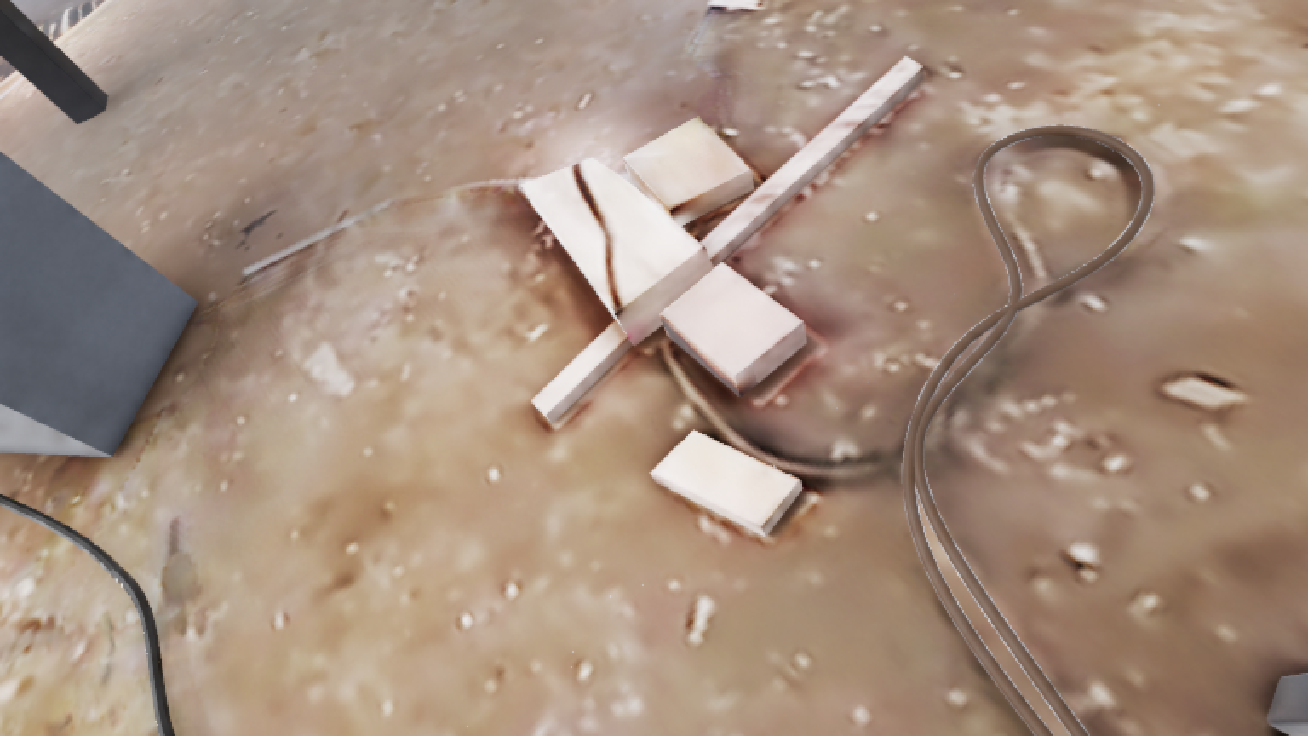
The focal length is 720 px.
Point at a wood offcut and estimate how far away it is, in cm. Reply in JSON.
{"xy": [719, 341], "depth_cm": 41.8}
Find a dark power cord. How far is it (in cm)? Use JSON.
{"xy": [152, 648], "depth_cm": 41.6}
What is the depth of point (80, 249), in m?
0.51
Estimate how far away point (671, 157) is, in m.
0.51
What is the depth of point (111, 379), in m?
0.53
